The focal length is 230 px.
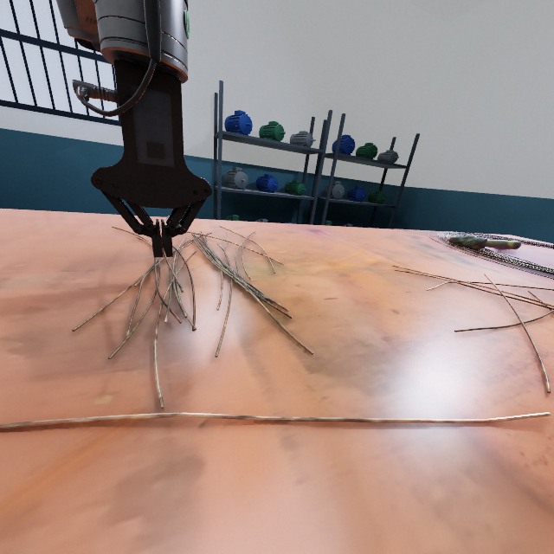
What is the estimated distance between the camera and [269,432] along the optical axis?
109 mm

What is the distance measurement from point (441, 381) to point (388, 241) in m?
0.49

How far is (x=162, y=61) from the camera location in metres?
0.15

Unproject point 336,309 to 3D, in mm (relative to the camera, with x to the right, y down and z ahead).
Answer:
(58, 32, 225)

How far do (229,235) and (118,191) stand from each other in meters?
0.26

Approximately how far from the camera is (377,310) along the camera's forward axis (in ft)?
0.77

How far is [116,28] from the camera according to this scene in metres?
0.14

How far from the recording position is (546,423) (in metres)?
0.13

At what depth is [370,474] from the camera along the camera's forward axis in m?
0.10

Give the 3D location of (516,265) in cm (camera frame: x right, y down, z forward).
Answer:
(50.4, -2.5, 48.5)

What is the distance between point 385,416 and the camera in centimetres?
12.3

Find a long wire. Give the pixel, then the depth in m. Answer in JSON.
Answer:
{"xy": [151, 415], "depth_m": 0.106}

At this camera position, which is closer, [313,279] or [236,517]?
[236,517]

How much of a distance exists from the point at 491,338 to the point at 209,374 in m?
0.24

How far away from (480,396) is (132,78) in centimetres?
31.3

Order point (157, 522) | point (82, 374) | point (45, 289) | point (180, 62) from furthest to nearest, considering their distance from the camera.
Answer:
point (45, 289) > point (180, 62) > point (82, 374) > point (157, 522)

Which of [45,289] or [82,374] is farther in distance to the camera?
[45,289]

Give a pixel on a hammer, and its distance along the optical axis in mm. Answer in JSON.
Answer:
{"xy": [512, 245], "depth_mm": 629}

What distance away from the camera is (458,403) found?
0.14 metres
